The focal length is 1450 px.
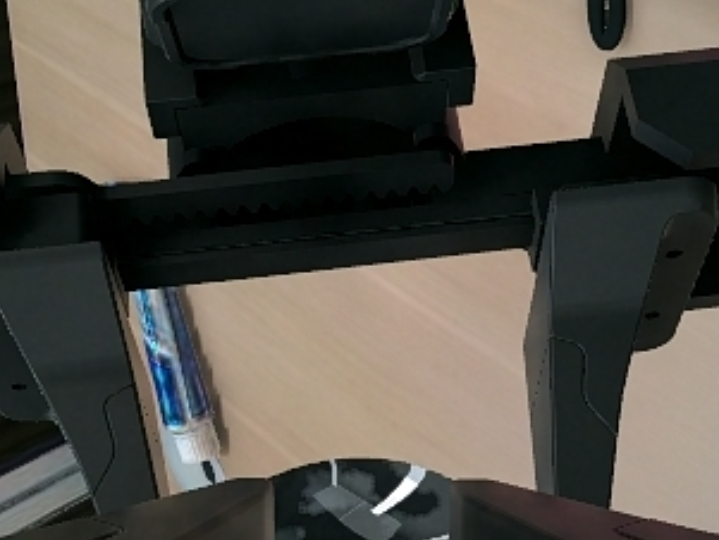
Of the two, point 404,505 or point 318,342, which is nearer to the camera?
point 404,505

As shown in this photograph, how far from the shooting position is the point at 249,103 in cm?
25.3

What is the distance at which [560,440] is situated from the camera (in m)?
0.24

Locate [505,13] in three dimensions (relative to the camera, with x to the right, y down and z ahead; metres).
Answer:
(0.064, -0.113, 0.634)

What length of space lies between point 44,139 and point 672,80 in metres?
0.83

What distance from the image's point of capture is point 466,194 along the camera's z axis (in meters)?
0.27

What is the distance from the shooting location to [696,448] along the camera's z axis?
64.9cm

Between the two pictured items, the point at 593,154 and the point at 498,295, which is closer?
the point at 593,154

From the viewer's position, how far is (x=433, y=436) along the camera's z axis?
801mm

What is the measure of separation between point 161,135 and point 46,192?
0.075 feet

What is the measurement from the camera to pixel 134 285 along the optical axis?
0.27m

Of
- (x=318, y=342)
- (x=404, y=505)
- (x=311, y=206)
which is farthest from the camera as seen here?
(x=318, y=342)

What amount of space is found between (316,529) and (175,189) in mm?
125

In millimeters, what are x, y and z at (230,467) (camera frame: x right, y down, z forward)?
(-89, 136, 1003)

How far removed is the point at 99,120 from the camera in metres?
0.96

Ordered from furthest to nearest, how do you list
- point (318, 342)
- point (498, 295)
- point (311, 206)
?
point (318, 342) > point (498, 295) > point (311, 206)

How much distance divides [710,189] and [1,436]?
46.68 inches

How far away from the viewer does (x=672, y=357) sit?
0.64 metres

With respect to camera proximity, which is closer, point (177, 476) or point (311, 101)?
point (311, 101)

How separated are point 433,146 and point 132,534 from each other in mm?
171

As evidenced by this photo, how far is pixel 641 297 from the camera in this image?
0.25 meters

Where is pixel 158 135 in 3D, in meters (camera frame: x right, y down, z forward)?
(-0.036, -0.024, 0.258)

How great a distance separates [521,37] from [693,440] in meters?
0.20
